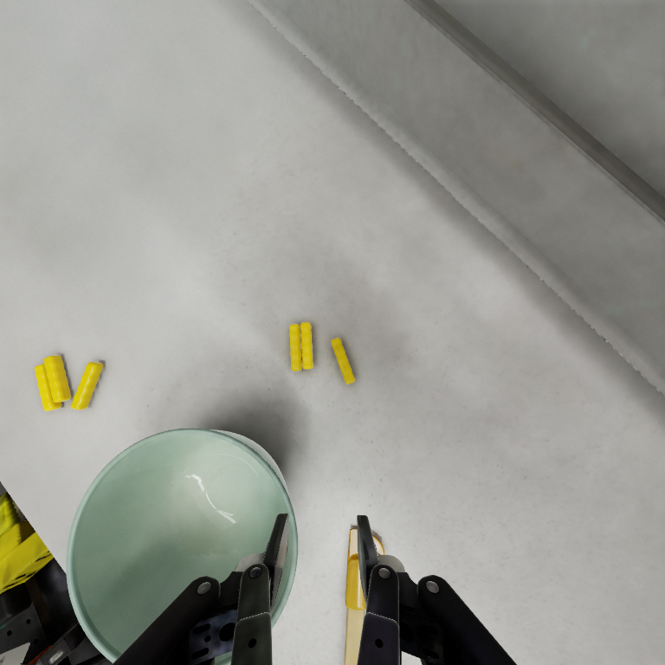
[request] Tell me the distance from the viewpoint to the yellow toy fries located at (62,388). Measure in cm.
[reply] About 26.1 cm
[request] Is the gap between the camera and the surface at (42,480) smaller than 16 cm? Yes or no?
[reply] No
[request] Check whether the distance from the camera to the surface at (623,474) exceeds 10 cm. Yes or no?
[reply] Yes
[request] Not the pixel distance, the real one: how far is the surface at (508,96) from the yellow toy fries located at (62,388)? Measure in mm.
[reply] About 521 mm
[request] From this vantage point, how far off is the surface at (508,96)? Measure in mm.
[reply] About 198 mm
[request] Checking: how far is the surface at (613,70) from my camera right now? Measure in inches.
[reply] About 6.3 in
